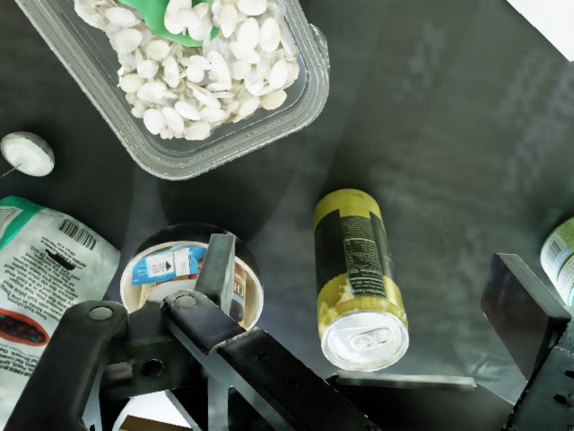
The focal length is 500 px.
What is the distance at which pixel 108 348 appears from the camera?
10.3 cm

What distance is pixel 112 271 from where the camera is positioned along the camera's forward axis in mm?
426

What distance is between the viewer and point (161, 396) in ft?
1.883

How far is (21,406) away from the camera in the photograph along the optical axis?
0.279 feet

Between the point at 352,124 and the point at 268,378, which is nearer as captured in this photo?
the point at 268,378

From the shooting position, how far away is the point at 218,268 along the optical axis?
0.453 feet

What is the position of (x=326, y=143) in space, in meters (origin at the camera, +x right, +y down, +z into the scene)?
(0.031, -0.057, 0.390)

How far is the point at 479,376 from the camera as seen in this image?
1.786ft

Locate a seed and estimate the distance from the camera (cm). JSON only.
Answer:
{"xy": [170, 10], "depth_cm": 29.4}

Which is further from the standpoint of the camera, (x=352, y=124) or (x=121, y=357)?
(x=352, y=124)

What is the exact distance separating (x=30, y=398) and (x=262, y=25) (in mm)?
250

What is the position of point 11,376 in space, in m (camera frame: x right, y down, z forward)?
(-0.168, 0.098, 0.301)

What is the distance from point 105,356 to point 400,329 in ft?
0.766

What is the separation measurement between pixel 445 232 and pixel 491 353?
17.5 centimetres

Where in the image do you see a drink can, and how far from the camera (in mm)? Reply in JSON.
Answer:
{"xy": [353, 294], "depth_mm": 304}

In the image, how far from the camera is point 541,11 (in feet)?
1.083

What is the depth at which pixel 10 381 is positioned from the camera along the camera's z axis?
0.298 meters

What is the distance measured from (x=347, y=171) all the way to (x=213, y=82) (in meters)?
0.139

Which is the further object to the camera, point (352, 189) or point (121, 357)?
point (352, 189)
